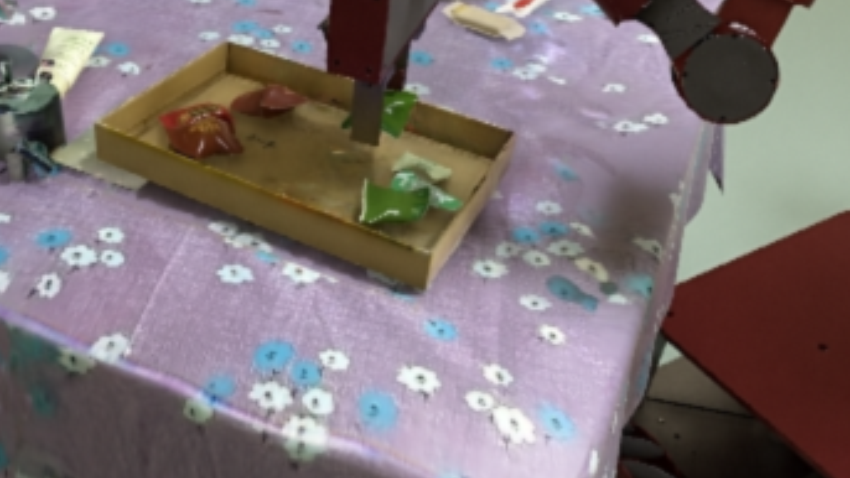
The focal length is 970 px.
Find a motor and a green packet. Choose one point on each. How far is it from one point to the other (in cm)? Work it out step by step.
Motor: pixel (8, 105), depth ≈ 80.2 cm
Green packet: pixel (417, 204), depth ≈ 78.4 cm
Difference in the image plane ≈ 34.6 cm
Depth difference = 80.2 - 78.4 = 1.8 cm
Distance = √(difference in the image plane² + depth difference²) = √(34.6² + 1.8²) = 34.6 cm
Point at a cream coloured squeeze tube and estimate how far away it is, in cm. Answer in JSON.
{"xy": [75, 48], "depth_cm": 95.9}
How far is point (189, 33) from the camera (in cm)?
104.7
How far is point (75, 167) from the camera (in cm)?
82.4
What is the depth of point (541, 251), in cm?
77.7
